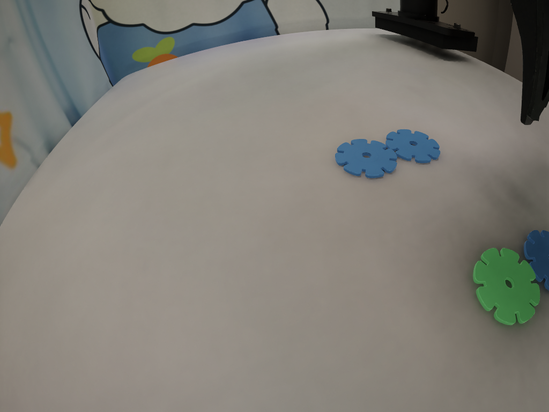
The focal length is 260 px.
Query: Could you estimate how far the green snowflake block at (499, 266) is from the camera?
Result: approximately 2.9 inches
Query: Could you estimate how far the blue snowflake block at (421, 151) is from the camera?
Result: approximately 5.0 inches
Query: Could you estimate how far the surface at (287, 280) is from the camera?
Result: approximately 3.5 inches
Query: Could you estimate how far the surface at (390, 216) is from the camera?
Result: approximately 4.0 inches
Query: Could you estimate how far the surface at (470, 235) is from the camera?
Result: approximately 3.5 inches
